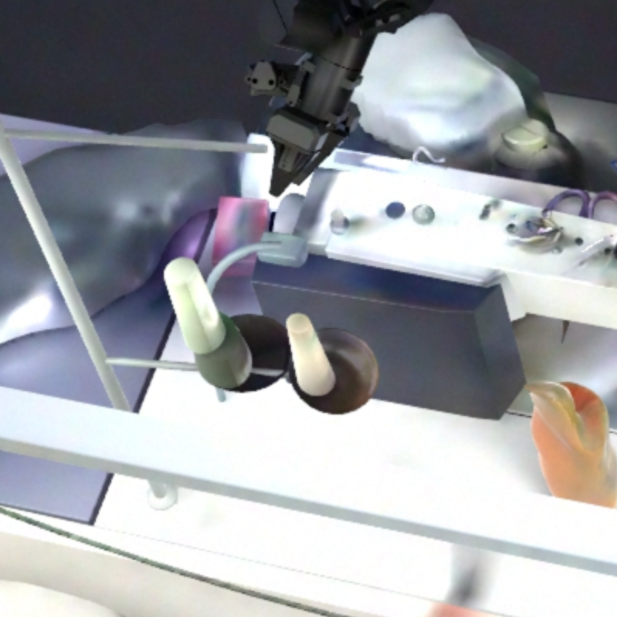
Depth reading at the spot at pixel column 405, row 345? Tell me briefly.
It's roughly 4.28 m from the lens.

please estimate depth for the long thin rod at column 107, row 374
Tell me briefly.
The depth is 4.16 m.

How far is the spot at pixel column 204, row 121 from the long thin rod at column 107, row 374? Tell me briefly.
Roughly 0.54 m in a straight line.

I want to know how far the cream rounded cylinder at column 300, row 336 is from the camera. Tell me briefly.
Roughly 3.98 m.

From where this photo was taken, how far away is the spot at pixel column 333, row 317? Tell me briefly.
4.27 m from the camera.

